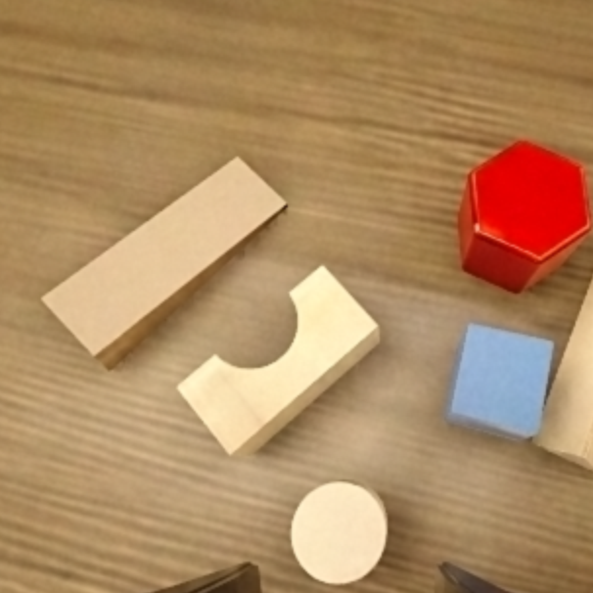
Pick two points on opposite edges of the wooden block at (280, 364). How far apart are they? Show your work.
Actual size ≈ 6.1 cm
Edge pixels: (207, 426), (357, 301)
Size in the image = √((357 - 207)² + (426 - 301)²) = 195 px
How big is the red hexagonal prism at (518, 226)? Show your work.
Actual size ≈ 5.3 cm
Edge pixels: (493, 285), (551, 150)
Size in the image = √((551 - 493)² + (285 - 150)²) = 147 px
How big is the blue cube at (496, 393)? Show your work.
Actual size ≈ 3.4 cm
Edge pixels: (488, 432), (510, 331)
Size in the image = √((510 - 488)² + (432 - 331)²) = 103 px
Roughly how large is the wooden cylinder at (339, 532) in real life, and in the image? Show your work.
Actual size ≈ 2.9 cm
Edge pixels: (291, 532), (387, 532)
Size in the image = 387 - 291 = 96 px
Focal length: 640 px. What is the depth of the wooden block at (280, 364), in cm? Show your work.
Distance from the camera = focal length × actual size / size in the image = 640 × 6.1 / 195 = 20.0 cm
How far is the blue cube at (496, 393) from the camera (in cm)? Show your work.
Distance from the camera = focal length × actual size / size in the image = 640 × 3.4 / 103 = 21.1 cm
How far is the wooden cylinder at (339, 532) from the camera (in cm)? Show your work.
Distance from the camera = focal length × actual size / size in the image = 640 × 2.9 / 96 = 19.3 cm
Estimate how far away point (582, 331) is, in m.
0.232
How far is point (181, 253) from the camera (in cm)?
23.4
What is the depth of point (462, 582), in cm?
9.3
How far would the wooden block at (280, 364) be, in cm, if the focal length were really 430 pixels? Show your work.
Distance from the camera = focal length × actual size / size in the image = 430 × 6.1 / 195 = 13.5 cm
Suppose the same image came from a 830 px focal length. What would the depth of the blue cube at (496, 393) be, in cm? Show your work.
Distance from the camera = focal length × actual size / size in the image = 830 × 3.4 / 103 = 27.4 cm
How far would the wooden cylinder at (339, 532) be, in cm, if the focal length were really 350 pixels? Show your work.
Distance from the camera = focal length × actual size / size in the image = 350 × 2.9 / 96 = 10.6 cm
